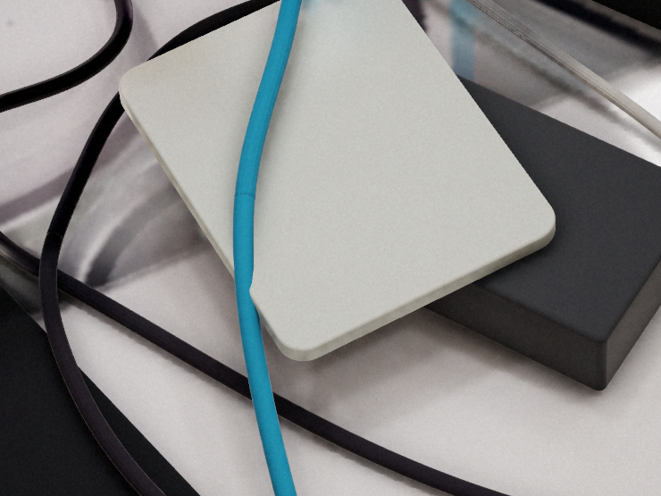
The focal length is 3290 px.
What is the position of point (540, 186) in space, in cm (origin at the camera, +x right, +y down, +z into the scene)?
(4.5, -1.3, 70.4)

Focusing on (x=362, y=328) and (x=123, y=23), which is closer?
(x=362, y=328)

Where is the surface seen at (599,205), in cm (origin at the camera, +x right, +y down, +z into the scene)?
(5.7, -0.9, 70.0)

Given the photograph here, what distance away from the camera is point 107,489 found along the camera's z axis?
0.688m

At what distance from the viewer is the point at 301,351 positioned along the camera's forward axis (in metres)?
0.678

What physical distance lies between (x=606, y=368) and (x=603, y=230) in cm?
3.0

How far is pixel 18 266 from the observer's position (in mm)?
724

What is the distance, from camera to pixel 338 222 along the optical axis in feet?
2.281

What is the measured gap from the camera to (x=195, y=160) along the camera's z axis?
27.83 inches

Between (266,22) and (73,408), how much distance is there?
0.318 feet

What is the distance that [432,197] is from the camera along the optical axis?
698mm

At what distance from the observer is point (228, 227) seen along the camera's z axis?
69.6 cm

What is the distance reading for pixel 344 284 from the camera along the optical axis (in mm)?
686

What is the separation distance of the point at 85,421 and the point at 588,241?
113 mm

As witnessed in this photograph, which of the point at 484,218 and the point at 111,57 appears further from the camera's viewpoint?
the point at 111,57

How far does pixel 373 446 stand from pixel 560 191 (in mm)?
68

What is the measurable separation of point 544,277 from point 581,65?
6.8 centimetres

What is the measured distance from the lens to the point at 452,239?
69.1cm

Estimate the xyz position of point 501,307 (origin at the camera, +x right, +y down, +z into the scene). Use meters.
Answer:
(0.036, 0.013, 0.693)

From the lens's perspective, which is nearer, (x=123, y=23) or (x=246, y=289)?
(x=246, y=289)

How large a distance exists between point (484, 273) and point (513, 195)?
0.019 meters
